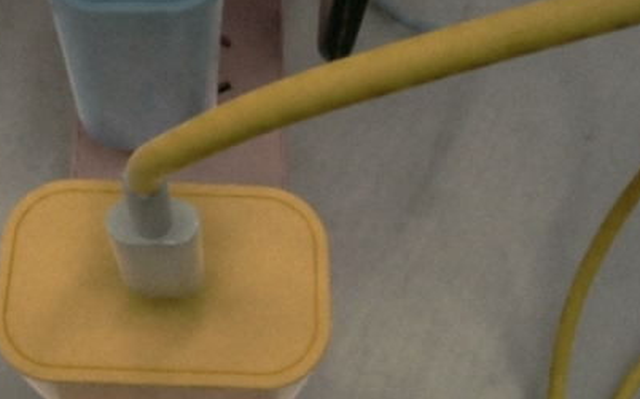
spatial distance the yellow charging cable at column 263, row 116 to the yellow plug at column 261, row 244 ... 44 millimeters
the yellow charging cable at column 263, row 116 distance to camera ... 53 millimeters
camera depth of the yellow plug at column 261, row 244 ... 96 millimeters
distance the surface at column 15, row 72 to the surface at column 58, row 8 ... 80 millimeters
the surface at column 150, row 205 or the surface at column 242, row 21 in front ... The surface at column 150, row 205
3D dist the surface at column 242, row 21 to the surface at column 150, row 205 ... 103 millimeters
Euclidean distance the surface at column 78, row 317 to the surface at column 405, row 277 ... 99 millimeters
